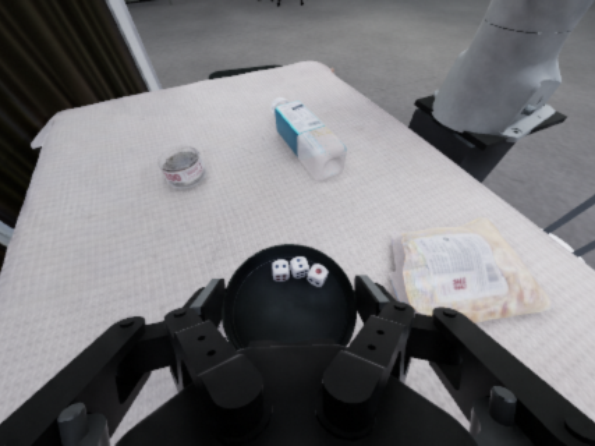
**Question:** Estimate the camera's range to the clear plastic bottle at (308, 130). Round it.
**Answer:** 35cm.

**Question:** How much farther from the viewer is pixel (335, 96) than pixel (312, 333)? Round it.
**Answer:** 37cm farther.

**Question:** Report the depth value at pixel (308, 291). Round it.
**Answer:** 16cm or so.

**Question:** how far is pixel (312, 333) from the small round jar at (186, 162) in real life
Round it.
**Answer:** About 30cm apart.

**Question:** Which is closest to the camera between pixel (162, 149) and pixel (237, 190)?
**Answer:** Pixel (237, 190) is closer to the camera.

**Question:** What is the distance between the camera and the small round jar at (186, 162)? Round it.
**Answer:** Its depth is about 33cm.

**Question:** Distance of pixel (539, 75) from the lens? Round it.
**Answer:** About 34cm from the camera.

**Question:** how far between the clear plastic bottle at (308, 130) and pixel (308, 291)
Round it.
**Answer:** Looks like 26cm.

